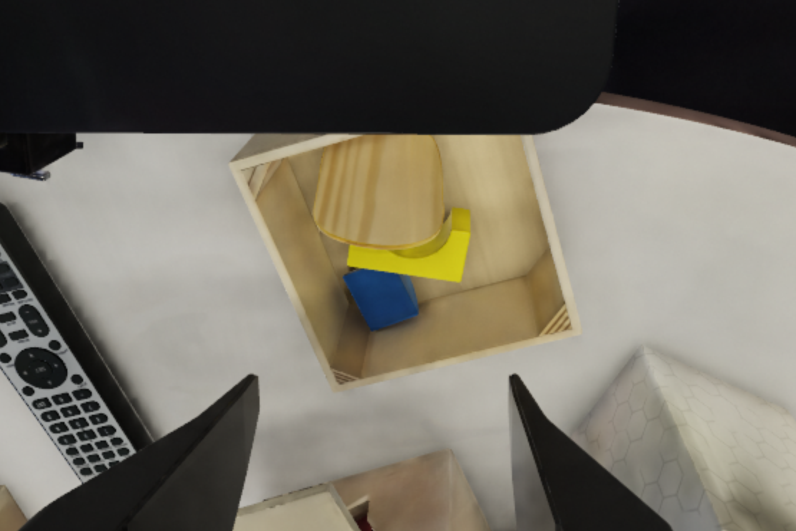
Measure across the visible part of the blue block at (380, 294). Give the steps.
Physical size ≈ 3.2 cm
Opposite edges: (357, 303), (412, 282)
Apparent size = √((412 - 357)² + (303 - 282)²) = 59 px
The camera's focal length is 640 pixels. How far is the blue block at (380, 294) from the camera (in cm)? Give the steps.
Distance from the camera = focal length · physical size / apparent size = 640 · 3.2 / 59 = 34.7 cm
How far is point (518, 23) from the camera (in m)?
0.166
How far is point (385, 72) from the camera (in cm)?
17.2
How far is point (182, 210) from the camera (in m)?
0.354
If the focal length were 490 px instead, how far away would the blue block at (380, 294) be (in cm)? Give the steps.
Distance from the camera = focal length · physical size / apparent size = 490 · 3.2 / 59 = 26.6 cm
